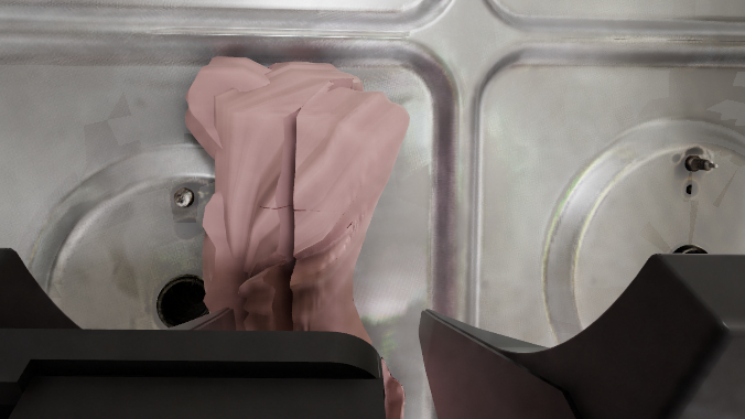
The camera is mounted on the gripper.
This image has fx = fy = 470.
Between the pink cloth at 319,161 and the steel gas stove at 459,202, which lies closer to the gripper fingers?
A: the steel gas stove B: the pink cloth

B

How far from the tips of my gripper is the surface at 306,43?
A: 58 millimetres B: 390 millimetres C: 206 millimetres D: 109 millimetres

D

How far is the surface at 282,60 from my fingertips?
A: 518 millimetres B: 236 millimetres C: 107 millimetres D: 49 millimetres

C

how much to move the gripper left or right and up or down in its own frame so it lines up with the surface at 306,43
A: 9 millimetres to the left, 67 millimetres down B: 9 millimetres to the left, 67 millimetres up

B

